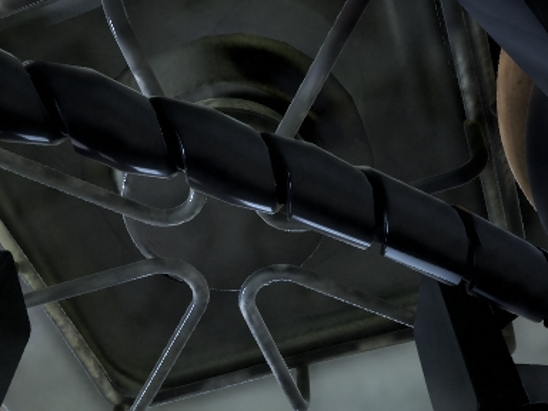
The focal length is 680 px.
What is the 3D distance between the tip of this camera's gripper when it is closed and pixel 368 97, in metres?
0.174

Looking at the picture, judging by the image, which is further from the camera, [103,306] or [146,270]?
[103,306]

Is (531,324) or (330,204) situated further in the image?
(531,324)

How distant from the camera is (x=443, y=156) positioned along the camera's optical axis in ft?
0.990

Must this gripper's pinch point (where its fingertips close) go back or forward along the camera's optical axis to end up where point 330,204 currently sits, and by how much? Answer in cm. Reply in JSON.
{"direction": "back", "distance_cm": 4.9}

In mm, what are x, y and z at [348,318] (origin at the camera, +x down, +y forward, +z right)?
(58, 348, 38)

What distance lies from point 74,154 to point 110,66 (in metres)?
0.047

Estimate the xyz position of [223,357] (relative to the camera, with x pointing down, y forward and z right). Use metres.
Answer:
(0.081, 0.360, -0.027)

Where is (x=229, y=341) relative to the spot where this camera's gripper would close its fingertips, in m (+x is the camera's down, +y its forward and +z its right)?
(0.062, 0.224, -0.014)

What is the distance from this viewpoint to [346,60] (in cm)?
28.5

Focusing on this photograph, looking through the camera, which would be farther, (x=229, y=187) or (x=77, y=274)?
(x=77, y=274)

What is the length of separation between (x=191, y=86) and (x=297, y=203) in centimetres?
21.2

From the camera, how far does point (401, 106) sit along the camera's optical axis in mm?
295

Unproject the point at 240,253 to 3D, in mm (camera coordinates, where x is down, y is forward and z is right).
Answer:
(21, 299, -15)

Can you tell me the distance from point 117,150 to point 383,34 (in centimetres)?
21.9

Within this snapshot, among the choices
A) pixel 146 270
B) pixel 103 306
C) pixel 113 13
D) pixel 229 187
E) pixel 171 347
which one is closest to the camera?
pixel 229 187

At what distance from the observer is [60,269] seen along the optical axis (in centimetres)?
33.2

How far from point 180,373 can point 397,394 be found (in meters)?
0.117

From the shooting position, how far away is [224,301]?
35.3 cm

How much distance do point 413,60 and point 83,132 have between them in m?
0.225

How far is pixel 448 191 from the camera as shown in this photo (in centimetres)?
31.3

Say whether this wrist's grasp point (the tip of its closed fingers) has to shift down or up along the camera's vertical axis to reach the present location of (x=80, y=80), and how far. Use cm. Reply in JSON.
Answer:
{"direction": "up", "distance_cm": 2.5}

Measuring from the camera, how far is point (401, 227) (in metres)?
0.091

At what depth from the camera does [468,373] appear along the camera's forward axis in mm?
98

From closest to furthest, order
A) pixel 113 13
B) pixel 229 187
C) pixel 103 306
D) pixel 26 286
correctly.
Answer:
pixel 229 187, pixel 113 13, pixel 26 286, pixel 103 306

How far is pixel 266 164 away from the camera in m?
0.085

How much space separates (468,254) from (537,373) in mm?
21
